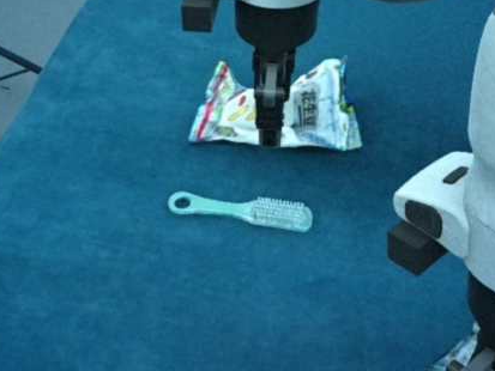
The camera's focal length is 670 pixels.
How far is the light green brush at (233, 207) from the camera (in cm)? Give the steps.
Physical size: about 16.1 cm
Edge pixels: (169, 198), (311, 218)
Size in pixels = sqrt((311 - 169)^2 + (218 - 198)^2) = 143 px
Depth = focal length * physical size / size in pixels = 670 * 16.1 / 143 = 75.4 cm
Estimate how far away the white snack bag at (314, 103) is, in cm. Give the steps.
Physical size: about 9.4 cm
Edge pixels: (310, 69), (320, 145)
Size in pixels = sqrt((320 - 310)^2 + (145 - 69)^2) = 77 px
Depth = focal length * physical size / size in pixels = 670 * 9.4 / 77 = 81.8 cm
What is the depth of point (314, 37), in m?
0.982
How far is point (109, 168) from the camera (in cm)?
80.6
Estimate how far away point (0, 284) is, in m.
0.692
